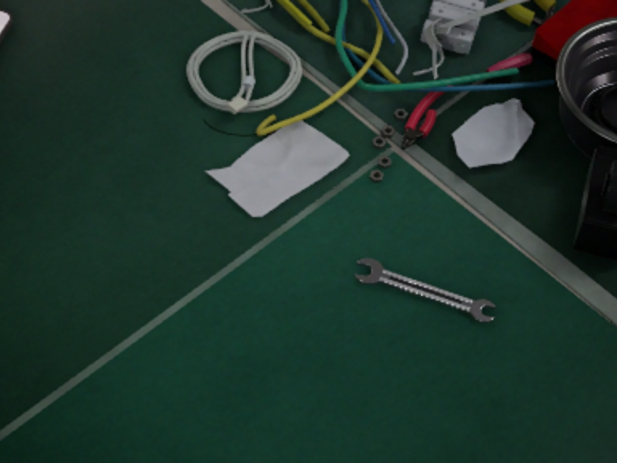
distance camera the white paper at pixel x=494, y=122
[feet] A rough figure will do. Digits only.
5
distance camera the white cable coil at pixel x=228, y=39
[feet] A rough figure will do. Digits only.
5
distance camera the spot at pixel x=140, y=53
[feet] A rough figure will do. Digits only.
5
